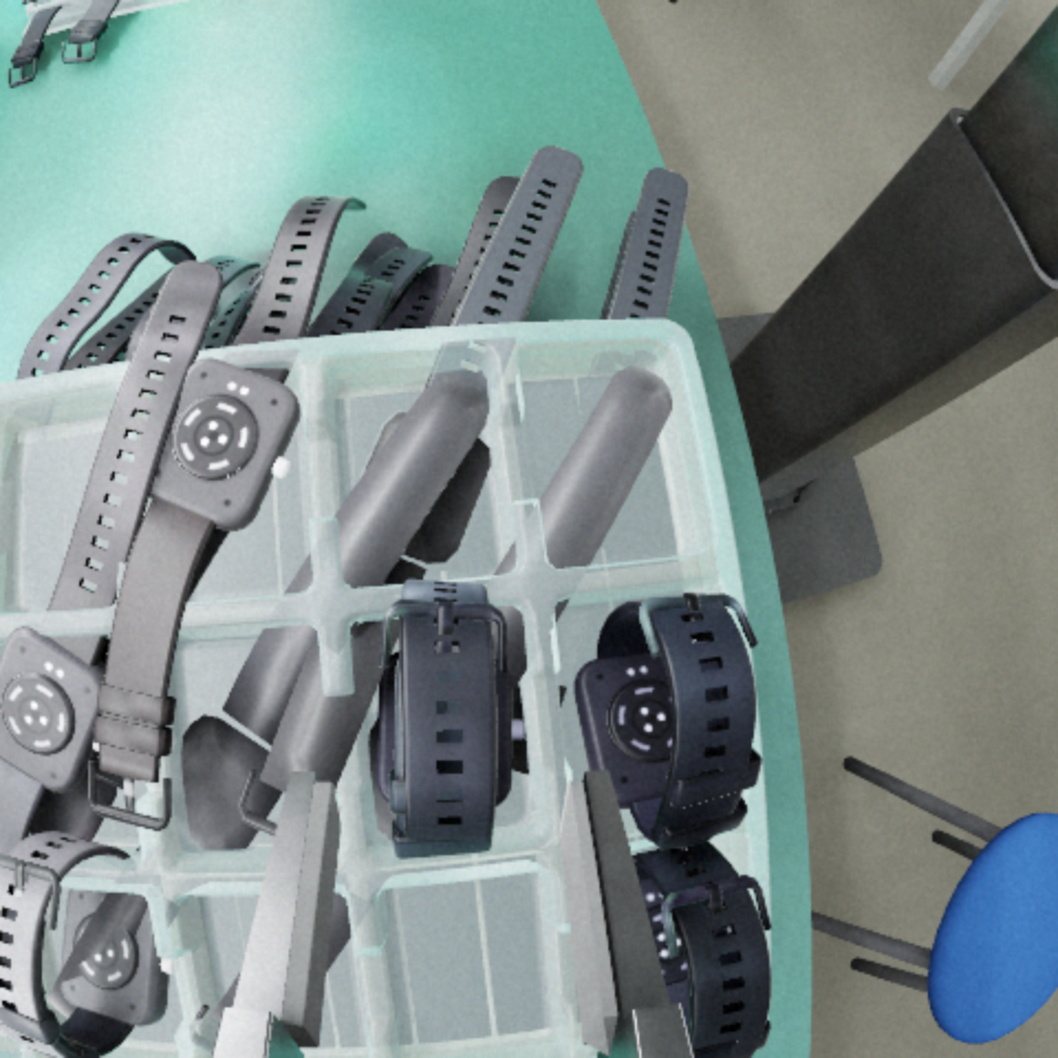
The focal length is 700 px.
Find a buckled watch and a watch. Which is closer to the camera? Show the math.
Buckled watch: pixel (461, 724), depth ≈ 14.1 cm
Watch: pixel (195, 298), depth ≈ 19.5 cm
Compare the depths: 14.1 < 19.5
Answer: buckled watch
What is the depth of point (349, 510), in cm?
19.1
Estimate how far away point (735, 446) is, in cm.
29.2
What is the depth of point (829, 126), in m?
1.250
